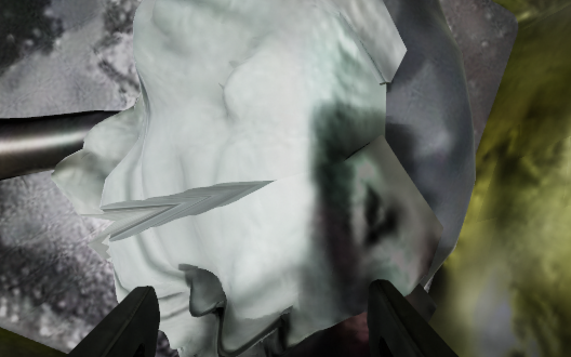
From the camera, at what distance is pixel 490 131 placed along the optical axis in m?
0.23

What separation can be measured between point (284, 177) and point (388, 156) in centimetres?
5.2

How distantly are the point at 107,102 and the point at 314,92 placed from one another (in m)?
0.16

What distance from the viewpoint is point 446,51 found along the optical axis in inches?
7.39

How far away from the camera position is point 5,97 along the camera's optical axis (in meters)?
0.21

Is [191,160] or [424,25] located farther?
[424,25]

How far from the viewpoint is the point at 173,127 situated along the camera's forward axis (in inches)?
4.41

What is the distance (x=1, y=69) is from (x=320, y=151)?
0.703 ft

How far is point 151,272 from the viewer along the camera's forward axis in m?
0.12

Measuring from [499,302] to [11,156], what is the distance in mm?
272

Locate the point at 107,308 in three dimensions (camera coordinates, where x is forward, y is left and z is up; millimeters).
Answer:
(211, 107, -78)

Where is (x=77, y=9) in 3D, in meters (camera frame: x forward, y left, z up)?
(0.218, 0.127, 0.104)

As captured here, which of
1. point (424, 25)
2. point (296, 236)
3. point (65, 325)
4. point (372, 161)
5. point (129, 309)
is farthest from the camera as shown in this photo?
point (65, 325)

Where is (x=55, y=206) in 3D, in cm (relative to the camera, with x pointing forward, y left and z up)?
(21.1, 13.8, -1.7)

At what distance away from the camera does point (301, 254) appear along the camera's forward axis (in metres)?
0.11

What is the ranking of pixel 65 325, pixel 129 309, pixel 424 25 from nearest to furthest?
pixel 129 309 < pixel 424 25 < pixel 65 325

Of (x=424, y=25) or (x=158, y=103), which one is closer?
(x=158, y=103)

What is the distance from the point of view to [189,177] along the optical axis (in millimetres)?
108

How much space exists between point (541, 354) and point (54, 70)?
291mm

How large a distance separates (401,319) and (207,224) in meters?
0.06

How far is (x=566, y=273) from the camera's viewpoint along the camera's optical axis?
149 mm

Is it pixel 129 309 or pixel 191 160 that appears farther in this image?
pixel 191 160

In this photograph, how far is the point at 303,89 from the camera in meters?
0.11
